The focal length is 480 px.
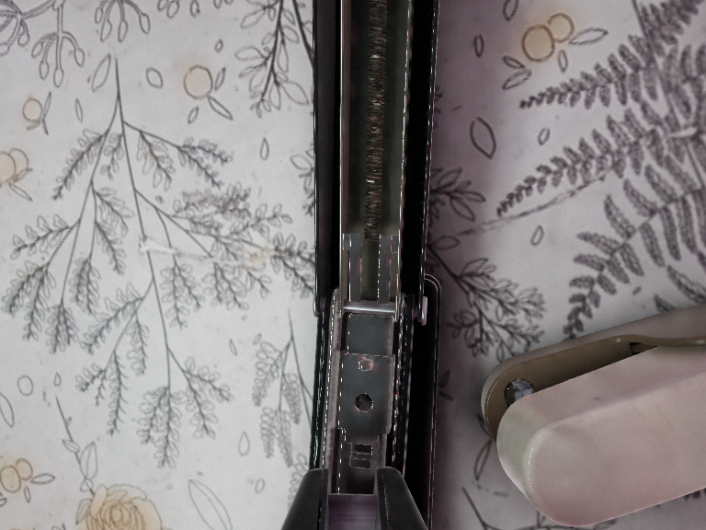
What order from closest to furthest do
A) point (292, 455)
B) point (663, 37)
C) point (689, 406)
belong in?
point (689, 406) < point (663, 37) < point (292, 455)

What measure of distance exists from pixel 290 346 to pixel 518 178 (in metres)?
0.079

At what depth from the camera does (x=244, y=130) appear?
13.8 centimetres

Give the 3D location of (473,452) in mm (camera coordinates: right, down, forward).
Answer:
(34, 52, 133)

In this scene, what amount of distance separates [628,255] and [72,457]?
17.6 centimetres

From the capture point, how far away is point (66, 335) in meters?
0.151

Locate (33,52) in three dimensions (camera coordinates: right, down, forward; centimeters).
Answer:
(-9.8, -6.5, 14.7)

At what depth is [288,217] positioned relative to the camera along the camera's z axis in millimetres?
137

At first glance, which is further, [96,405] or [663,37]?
[96,405]

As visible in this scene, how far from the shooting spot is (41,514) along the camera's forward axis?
15.7cm

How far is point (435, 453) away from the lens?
135 mm

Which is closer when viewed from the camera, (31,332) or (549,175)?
(549,175)

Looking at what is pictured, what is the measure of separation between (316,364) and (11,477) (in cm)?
11.5

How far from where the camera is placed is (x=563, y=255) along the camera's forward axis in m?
0.126

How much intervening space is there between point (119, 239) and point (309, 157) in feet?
0.211

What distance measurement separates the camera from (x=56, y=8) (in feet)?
0.474

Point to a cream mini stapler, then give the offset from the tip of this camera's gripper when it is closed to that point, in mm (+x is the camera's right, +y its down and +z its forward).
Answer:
(617,405), offset (50, -21, -8)

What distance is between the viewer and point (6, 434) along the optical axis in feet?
0.515
